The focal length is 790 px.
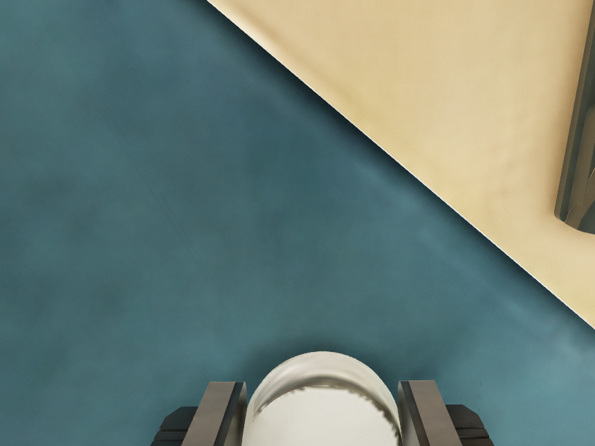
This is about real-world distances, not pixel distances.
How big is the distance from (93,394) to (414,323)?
7.5cm

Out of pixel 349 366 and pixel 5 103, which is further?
pixel 5 103

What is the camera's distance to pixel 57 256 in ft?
0.58

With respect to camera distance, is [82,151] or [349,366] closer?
[349,366]

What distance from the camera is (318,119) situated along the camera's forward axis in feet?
0.56

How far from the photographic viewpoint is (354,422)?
141 mm

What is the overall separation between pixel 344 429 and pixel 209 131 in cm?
7.0

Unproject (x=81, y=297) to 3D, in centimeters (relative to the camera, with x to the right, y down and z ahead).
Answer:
(-4.8, 1.7, 17.8)

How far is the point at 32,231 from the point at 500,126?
0.10 metres

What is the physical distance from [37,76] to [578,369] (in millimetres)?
135

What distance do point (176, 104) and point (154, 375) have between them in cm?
6.1

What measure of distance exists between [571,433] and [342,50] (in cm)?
10.2

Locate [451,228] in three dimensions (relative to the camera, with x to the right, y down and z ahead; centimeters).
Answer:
(3.4, 0.1, 17.3)

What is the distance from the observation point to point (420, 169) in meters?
0.16

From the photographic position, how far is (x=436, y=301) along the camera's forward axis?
0.575 feet

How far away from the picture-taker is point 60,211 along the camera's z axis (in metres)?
0.17

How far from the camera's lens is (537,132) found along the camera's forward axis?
15.9 cm

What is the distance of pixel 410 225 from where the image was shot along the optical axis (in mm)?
173

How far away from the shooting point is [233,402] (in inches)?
5.53

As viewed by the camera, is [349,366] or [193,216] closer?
[349,366]

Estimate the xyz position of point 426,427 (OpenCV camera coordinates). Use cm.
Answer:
(2.1, 3.4, 12.8)
